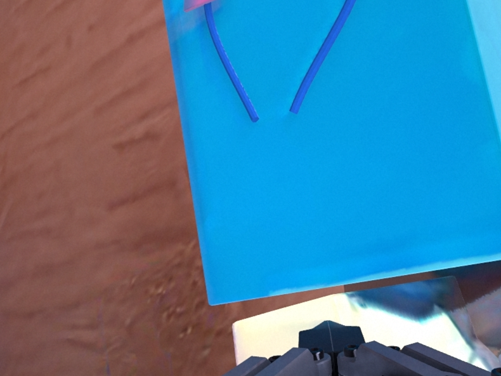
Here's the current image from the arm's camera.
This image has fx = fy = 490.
point (192, 104) alignment move from the gripper's centerline: 0.091 m to the left / 0.120 m up
